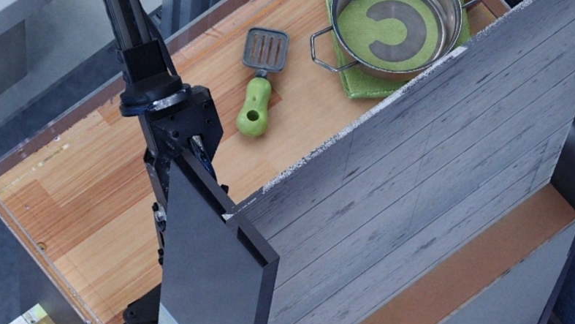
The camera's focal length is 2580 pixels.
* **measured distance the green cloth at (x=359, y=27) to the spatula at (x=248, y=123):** 0.12 m.
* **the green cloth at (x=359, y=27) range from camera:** 1.98 m.
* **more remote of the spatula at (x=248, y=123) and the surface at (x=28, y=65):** The surface at (x=28, y=65).
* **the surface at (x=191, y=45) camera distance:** 1.98 m.
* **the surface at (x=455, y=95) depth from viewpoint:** 1.59 m.
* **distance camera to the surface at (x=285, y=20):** 1.99 m.
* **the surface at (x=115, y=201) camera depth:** 1.92 m.
